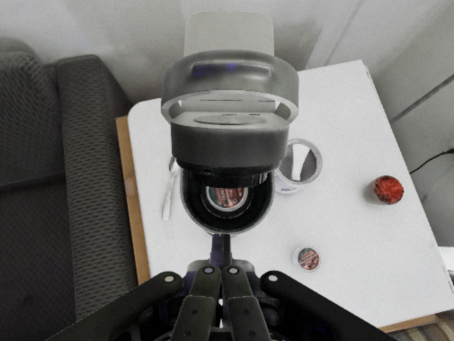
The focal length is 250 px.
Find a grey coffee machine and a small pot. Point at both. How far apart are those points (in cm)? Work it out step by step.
Grey coffee machine: at (210, 86), depth ≈ 16.0 cm
Small pot: at (393, 192), depth ≈ 49.2 cm
Offset in the image plane ≈ 34.9 cm
Depth offset = 49.2 - 16.0 = 33.2 cm
Straight-line distance = √(offset in the image plane² + depth offset²) = √(34.9² + 33.2²) = 48.2 cm
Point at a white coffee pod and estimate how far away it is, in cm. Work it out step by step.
Pixel: (306, 254)
Edges: (298, 248), (318, 268)
Size in the image = √((318 - 298)² + (268 - 248)²) = 28 px
Actual size ≈ 5.3 cm
Distance from the camera = focal length × actual size / size in the image = 250 × 5.3 / 28 = 47.3 cm
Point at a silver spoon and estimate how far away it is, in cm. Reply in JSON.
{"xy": [166, 208], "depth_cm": 55.1}
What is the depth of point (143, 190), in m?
0.566
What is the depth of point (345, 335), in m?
0.087
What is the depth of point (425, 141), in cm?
95.4
